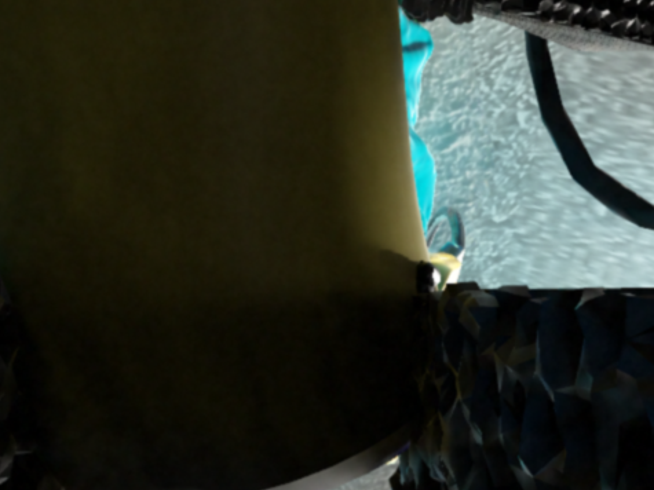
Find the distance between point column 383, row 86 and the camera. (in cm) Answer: Along the camera's viewing axis, point column 383, row 86 is 6.8 centimetres out.
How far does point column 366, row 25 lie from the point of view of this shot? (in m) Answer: The camera is separated from point column 366, row 25 by 0.065 metres.
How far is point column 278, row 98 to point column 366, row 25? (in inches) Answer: Measured point to point, point column 278, row 98 and point column 366, row 25 are 0.4 inches apart.
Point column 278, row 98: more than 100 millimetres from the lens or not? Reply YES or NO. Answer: NO
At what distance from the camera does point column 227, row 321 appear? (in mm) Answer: Point column 227, row 321 lies at roughly 61 millimetres from the camera.
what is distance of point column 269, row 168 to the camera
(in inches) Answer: Relative to the camera, point column 269, row 168 sits at a depth of 2.4 inches.
